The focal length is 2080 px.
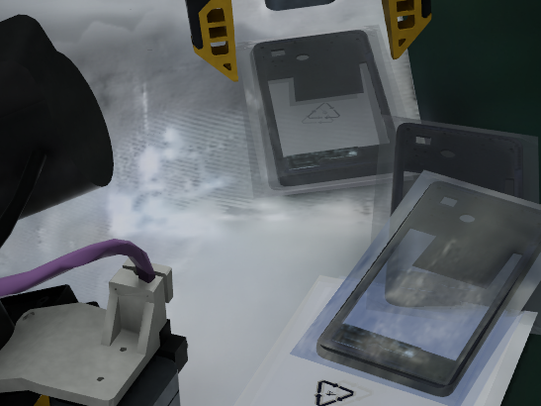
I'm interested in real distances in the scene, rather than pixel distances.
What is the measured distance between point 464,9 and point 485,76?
3.51 inches

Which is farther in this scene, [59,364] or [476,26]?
[476,26]

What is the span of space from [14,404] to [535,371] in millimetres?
332

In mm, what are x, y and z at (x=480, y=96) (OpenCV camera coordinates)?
(131, -67, 1304)

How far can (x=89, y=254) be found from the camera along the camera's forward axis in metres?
0.760

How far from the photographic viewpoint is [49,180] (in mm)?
794

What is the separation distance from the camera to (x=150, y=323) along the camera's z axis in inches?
32.29

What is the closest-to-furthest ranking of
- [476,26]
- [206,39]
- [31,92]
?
1. [31,92]
2. [206,39]
3. [476,26]

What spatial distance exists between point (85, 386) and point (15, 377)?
1.17 inches

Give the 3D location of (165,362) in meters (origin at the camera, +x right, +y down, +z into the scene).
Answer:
(-0.042, 0.064, 0.829)

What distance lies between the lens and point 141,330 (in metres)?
0.822

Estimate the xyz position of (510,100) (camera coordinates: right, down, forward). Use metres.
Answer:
(0.150, -0.064, 1.297)

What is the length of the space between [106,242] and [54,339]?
0.252ft

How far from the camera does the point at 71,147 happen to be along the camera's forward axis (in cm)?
79.2

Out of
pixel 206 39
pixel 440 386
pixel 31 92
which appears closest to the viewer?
pixel 31 92

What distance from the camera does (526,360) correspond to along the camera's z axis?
1085 millimetres

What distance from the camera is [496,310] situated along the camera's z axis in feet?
3.550

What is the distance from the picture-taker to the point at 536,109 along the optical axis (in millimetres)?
1286

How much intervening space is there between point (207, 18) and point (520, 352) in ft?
1.033

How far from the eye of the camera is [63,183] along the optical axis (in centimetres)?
79.6

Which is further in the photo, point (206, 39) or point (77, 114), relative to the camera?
point (206, 39)

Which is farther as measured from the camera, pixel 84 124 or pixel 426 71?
pixel 426 71

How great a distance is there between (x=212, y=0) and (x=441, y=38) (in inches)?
7.58
